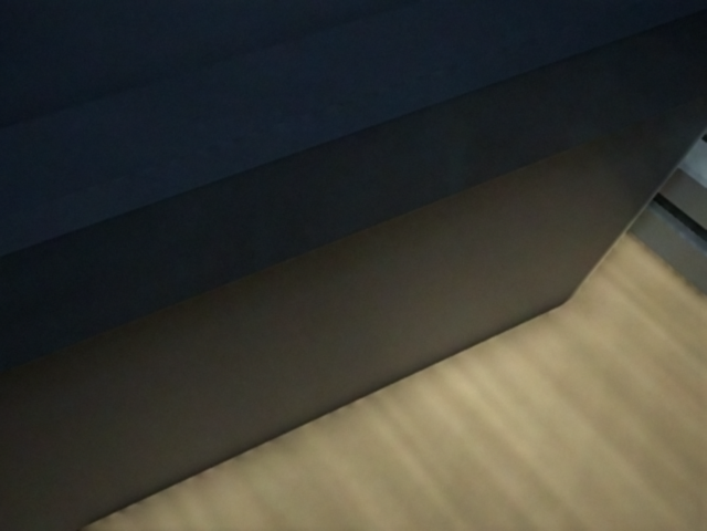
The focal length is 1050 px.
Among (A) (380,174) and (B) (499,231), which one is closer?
(A) (380,174)

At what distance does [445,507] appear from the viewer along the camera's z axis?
287 millimetres

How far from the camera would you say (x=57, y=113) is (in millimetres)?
167

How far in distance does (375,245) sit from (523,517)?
10.1 cm

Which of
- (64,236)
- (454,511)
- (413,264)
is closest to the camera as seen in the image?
(64,236)

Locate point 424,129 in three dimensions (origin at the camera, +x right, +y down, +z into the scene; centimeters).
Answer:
(1.3, -2.4, 18.7)

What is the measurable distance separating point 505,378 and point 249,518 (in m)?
0.09

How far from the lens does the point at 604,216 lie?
0.29 m

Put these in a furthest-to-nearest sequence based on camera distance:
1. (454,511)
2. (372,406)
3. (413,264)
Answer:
(372,406), (454,511), (413,264)

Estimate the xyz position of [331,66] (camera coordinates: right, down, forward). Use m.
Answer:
(-0.004, -0.034, 0.180)

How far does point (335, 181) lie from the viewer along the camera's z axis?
0.603 ft

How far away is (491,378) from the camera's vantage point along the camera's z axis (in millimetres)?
321

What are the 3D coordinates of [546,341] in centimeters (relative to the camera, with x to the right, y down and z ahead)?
(6.1, 2.4, 33.3)

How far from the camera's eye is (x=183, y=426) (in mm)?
259

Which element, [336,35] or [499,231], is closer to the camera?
[336,35]

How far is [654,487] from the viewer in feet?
0.96

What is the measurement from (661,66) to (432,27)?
0.179ft

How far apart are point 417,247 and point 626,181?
0.07 metres

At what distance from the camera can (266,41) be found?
204 millimetres

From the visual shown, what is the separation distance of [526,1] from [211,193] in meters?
0.07

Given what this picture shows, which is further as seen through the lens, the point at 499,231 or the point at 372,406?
the point at 372,406

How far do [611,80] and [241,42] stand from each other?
7.3cm

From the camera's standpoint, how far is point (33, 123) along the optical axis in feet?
0.54
